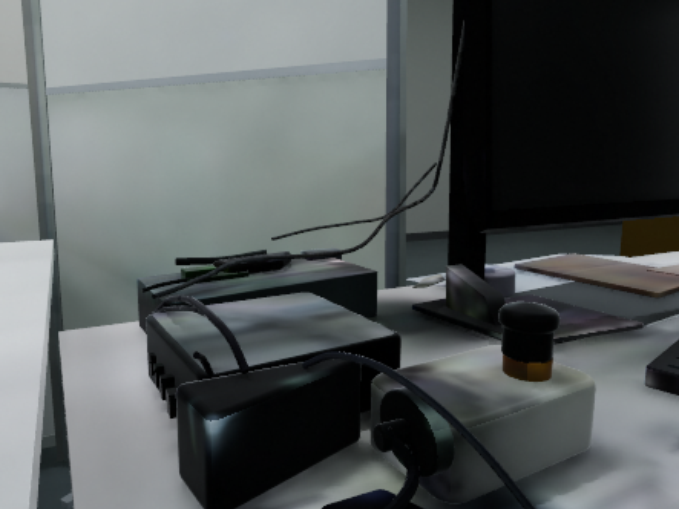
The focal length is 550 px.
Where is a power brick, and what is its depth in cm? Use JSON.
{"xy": [284, 422], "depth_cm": 28.9}
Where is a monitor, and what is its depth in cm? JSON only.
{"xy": [641, 59], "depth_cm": 55.8}
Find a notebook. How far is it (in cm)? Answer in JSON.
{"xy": [644, 285], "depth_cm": 68.2}
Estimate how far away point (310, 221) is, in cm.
105.3
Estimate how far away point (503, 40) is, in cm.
47.9
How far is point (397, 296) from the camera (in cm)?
67.3
